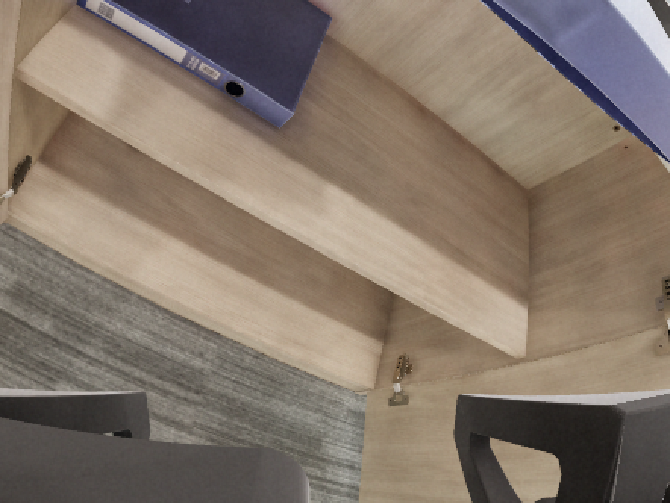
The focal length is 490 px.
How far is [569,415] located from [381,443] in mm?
1002

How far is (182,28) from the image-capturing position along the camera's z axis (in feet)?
1.77

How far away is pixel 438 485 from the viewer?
2.728 feet

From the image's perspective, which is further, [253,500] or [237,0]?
[237,0]

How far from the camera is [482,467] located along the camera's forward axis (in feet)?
0.38

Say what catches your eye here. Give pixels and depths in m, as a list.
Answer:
- dark blue folder (232, 21): 0.590 m

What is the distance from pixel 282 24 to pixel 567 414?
26.58 inches

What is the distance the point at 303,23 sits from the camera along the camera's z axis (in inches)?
26.42

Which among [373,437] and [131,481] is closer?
[131,481]

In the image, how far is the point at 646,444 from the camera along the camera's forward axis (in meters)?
0.06

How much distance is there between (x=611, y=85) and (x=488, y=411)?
0.590 feet

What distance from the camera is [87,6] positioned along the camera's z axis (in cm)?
50.0

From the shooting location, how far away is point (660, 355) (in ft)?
1.89

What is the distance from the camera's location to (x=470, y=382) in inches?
33.79

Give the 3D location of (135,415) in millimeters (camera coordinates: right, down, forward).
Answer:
(-54, 46, 123)

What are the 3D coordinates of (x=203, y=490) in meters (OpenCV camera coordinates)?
(-0.014, 0.026, 0.048)

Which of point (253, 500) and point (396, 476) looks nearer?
point (253, 500)

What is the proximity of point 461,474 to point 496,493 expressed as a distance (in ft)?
2.60
